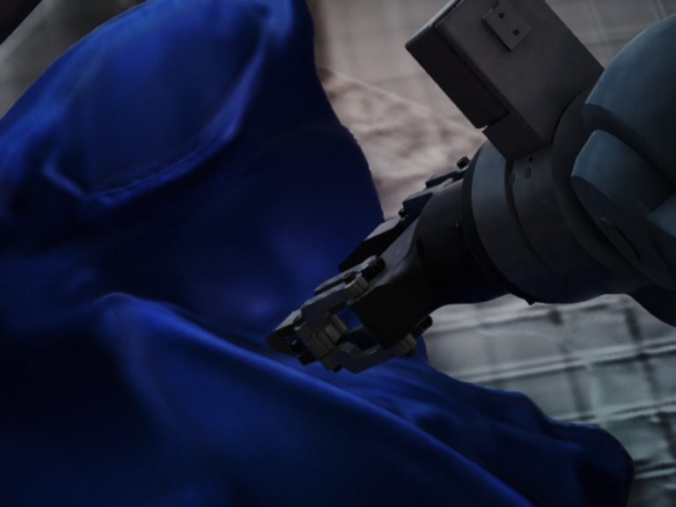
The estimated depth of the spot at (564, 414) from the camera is 120.2 cm.
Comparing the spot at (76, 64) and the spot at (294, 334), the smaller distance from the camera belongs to the spot at (294, 334).
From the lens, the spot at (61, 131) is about 124.4 cm away.
